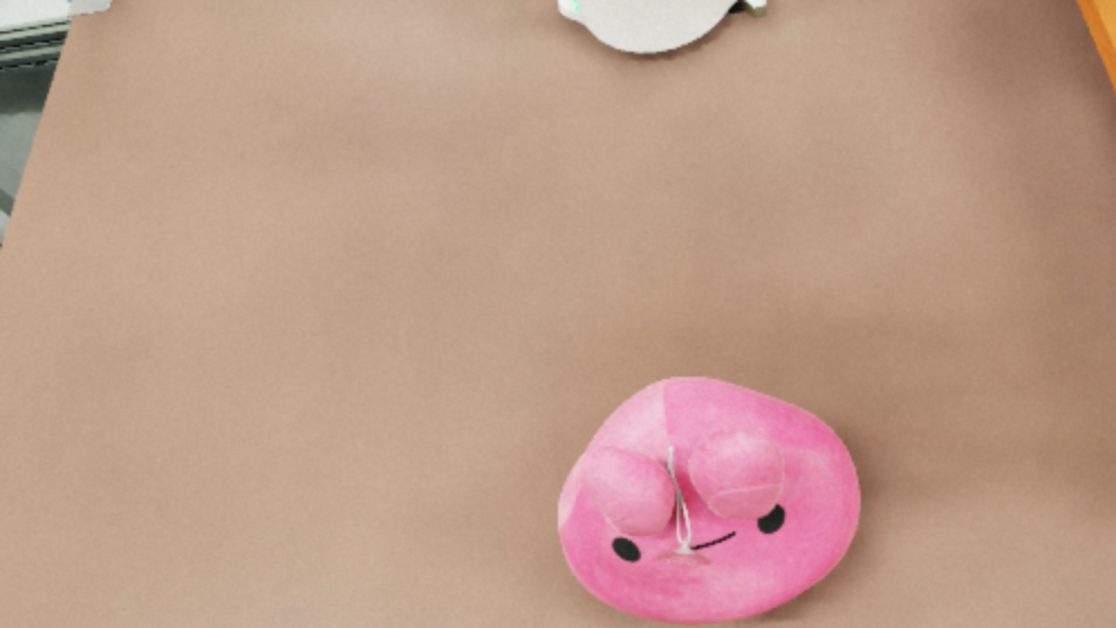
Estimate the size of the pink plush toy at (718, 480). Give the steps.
True size ≈ 15.4 cm
Endpoints: (671, 623), (748, 390)
Size in the image = √((748 − 671)² + (623 − 390)²) = 245 px
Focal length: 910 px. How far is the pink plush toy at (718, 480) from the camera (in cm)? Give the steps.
Depth = focal length × true size / size in the image = 910 × 15.4 / 245 = 57.2 cm
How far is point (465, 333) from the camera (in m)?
0.772
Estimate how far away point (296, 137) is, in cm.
90.8
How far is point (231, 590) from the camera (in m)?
0.724
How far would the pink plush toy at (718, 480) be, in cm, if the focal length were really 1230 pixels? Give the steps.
Depth = focal length × true size / size in the image = 1230 × 15.4 / 245 = 77.3 cm
